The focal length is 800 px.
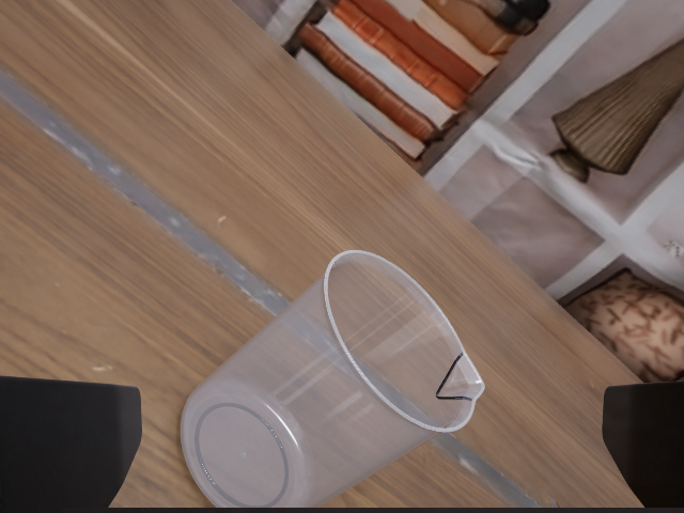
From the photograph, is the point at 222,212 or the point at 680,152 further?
the point at 680,152

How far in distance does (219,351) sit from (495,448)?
0.202 metres

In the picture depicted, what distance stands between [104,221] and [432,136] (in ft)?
1.129

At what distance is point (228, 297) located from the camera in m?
0.386

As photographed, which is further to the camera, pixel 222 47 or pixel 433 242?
pixel 433 242

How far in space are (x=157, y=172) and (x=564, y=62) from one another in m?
0.339

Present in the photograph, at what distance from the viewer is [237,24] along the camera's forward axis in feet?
1.908

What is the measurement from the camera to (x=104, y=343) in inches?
12.42

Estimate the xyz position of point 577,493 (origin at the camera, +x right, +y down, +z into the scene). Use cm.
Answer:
(15.3, 15.3, 51.7)

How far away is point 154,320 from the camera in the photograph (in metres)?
0.343

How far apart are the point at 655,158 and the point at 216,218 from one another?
388mm

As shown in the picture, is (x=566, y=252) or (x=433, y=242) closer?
(x=433, y=242)

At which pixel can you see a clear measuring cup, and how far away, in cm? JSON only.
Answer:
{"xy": [257, 429], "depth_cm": 28.0}

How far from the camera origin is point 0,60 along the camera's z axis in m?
0.373

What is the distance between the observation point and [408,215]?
23.28 inches

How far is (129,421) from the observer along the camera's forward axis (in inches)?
5.57

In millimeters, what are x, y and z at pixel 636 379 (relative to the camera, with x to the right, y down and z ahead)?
(268, 112, 725)

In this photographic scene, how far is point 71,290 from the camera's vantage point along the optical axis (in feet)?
1.049
